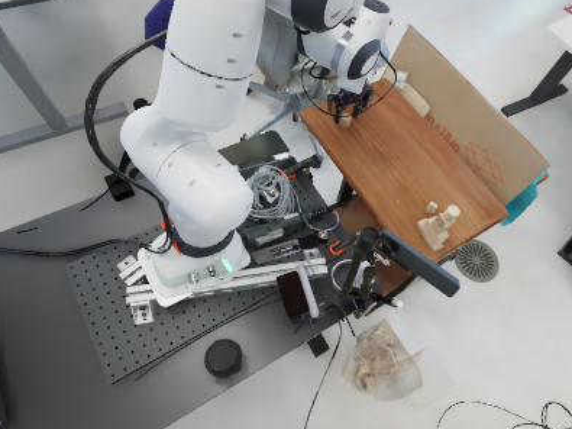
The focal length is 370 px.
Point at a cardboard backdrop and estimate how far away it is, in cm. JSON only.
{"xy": [495, 141], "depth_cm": 104.8}
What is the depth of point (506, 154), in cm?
103.5
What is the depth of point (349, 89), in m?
0.914
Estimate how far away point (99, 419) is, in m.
0.759
